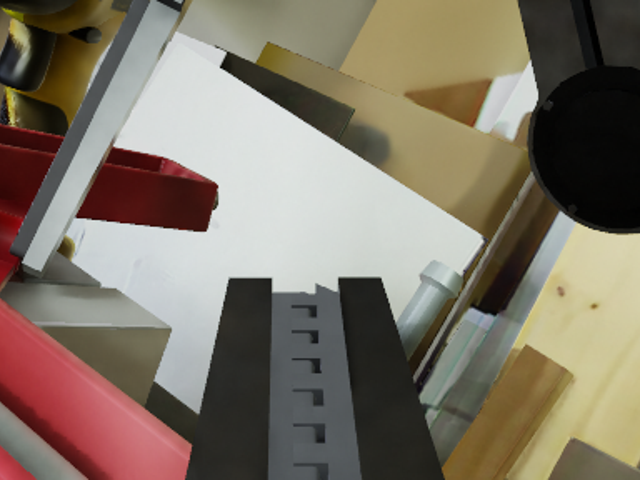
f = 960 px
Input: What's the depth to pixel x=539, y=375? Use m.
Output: 1.31
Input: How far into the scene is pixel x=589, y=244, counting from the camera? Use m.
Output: 1.39
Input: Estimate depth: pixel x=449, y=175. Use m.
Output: 1.52
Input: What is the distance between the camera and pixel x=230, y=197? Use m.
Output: 1.51
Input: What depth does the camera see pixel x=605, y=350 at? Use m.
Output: 1.34
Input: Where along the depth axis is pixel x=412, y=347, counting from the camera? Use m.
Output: 0.09
